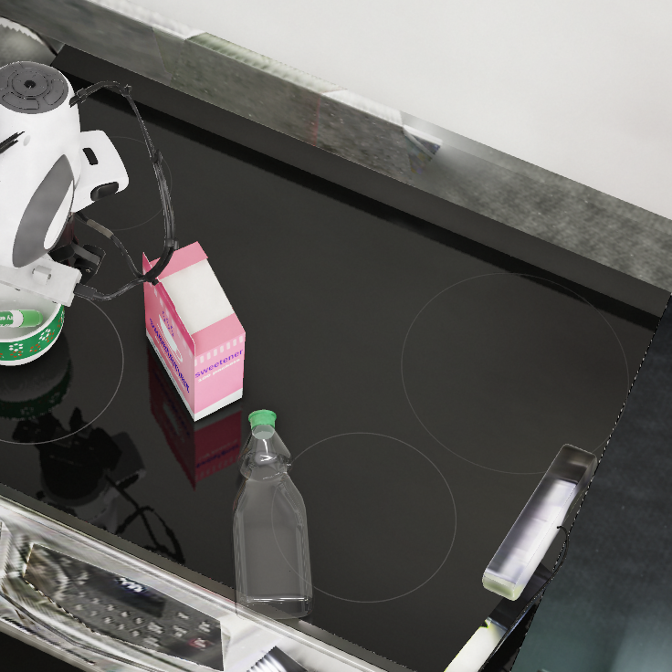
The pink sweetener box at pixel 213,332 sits 1.94 metres from the camera.
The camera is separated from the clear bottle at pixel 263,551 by 1.92 metres.
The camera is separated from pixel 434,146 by 2.15 metres.
